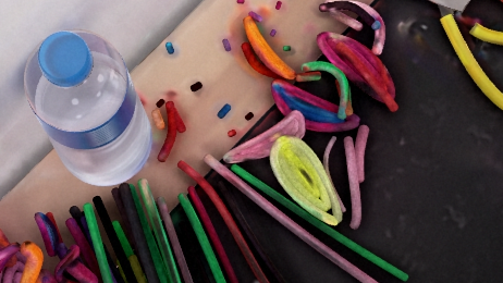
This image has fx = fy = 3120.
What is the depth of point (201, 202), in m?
2.043
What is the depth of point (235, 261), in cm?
203.4
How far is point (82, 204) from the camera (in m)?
2.049
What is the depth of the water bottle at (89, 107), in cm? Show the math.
Actual size ≈ 6.1 cm
Edge pixels: (44, 130), (133, 85)
Size in pixels = √((133 − 44)² + (130 − 85)²) = 100 px
Depth = focal length × actual size / size in pixels = 3120 × 6.1 / 100 = 190.3 cm
